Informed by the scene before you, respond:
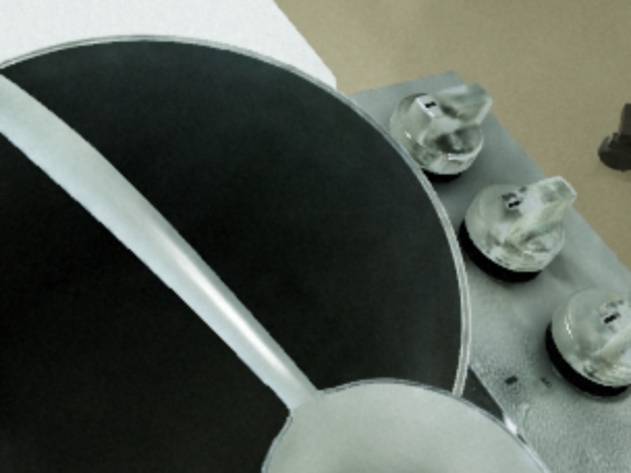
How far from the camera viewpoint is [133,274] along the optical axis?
0.40 metres

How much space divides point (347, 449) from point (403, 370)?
0.315 feet

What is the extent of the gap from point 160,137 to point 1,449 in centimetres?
14.1

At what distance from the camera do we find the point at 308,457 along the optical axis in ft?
0.69

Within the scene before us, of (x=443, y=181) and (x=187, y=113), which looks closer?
(x=187, y=113)

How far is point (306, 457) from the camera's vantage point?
0.21m

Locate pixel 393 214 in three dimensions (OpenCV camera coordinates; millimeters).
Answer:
(26, -7, 303)

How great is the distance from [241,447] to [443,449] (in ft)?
0.53

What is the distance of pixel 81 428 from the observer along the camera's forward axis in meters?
0.36

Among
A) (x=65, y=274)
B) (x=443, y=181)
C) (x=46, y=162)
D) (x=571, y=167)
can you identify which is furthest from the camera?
(x=571, y=167)

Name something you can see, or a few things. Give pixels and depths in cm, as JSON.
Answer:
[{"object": "range knob", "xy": [432, 121], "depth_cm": 46.1}]

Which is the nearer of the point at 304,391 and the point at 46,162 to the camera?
the point at 304,391

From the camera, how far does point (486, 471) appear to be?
213 millimetres

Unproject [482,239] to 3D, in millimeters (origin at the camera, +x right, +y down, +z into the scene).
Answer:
(84, 2, 448)

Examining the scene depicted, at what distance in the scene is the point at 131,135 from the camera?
33.7 cm

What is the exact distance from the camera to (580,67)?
1.80m

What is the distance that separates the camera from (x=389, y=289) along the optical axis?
12.65 inches

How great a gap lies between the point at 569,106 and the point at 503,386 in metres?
1.43
